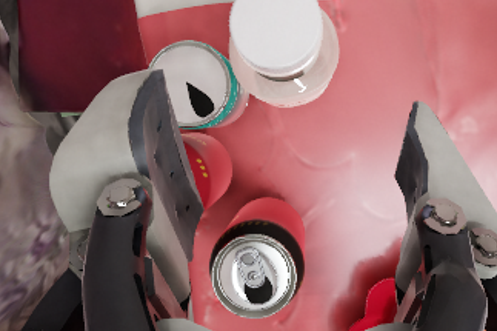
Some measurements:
Looking at this frame, how far are the fingertips from the spot at (297, 168)? -> 252mm.
how far is the spot at (294, 2) in front of gripper along the direction its pointing -> 63mm.
The spot at (294, 2), left or right of the fingertips, and how much? -> Left by 2mm.
